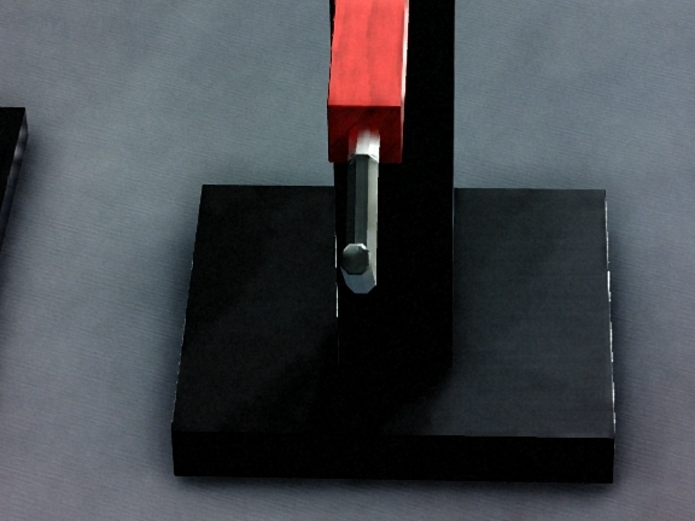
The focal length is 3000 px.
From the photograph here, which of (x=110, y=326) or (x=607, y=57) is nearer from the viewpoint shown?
(x=110, y=326)

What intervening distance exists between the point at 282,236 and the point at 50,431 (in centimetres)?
6.4

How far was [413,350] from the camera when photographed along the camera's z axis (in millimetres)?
579

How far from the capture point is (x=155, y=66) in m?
0.68

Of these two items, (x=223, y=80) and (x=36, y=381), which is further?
(x=223, y=80)

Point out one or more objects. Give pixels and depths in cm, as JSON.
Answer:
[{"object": "black upright stand", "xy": [354, 286], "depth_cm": 39.4}]

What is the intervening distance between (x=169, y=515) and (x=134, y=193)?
0.10 m

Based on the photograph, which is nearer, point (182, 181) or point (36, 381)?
point (36, 381)

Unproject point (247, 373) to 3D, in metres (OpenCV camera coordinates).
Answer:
(-0.019, 0.022, 0.581)

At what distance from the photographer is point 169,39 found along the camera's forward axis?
69.0 cm

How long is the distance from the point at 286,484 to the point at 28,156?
0.12m

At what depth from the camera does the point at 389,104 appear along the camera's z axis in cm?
40.4

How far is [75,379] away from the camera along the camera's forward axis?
600mm

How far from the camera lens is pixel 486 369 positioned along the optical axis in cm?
58.1

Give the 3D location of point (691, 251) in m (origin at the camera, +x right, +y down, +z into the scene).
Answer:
(0.072, -0.002, 0.627)

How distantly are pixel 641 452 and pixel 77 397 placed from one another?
0.11 m

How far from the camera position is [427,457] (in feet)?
1.87

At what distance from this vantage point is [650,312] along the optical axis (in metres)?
0.61
